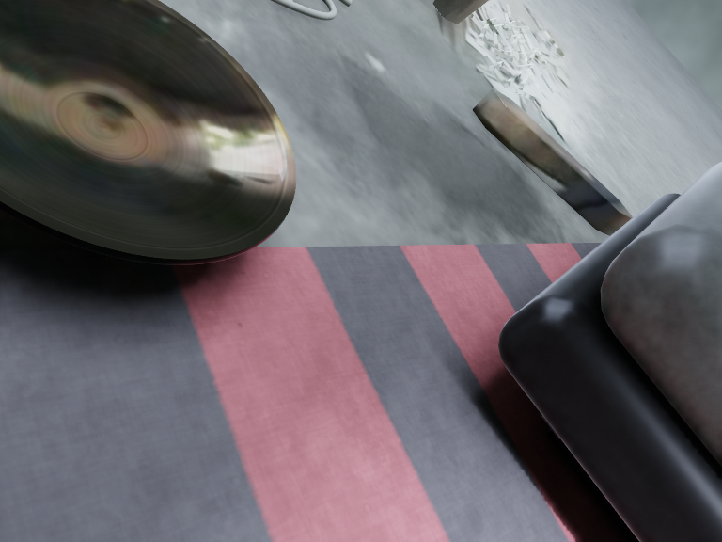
Q1. Estimate the distance from the camera to pixel (199, 437). Answer in m.
A1. 0.31

Q2. How far is the brown bar @ (498, 119) from pixel (35, 527) (m)?
A2. 0.69

Q3. the depth at the brown bar @ (498, 119) (m)?
A3. 0.80

Q4. Which sits closer to the camera, pixel (652, 452) or pixel (275, 513), in this frame?
A4. pixel (275, 513)

Q5. Give me the depth of pixel (249, 219). Answer in m.
A5. 0.35

Q6. Report the depth value at pixel (240, 539). Answer in m.
A6. 0.29

